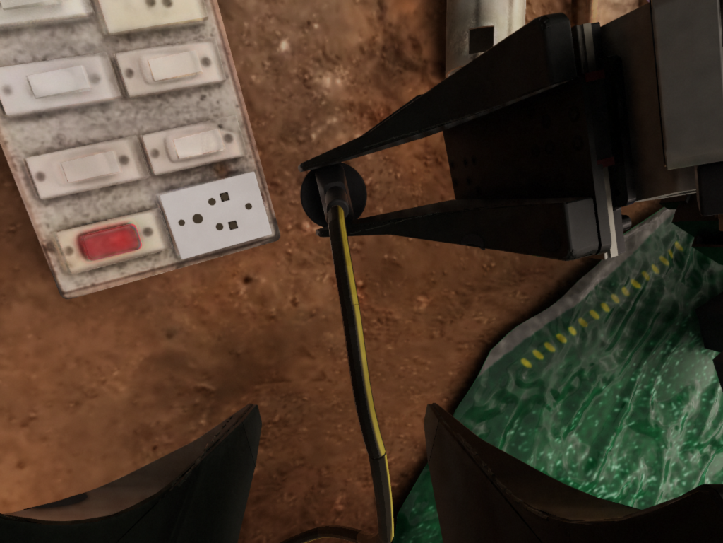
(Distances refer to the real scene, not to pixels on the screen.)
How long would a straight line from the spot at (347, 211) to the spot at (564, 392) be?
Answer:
35.8 cm
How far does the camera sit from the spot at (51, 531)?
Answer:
5.1 cm
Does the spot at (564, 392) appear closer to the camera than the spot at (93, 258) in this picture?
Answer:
no
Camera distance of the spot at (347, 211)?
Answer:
19.4 cm
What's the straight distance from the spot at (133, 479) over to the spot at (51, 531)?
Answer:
3.5 cm
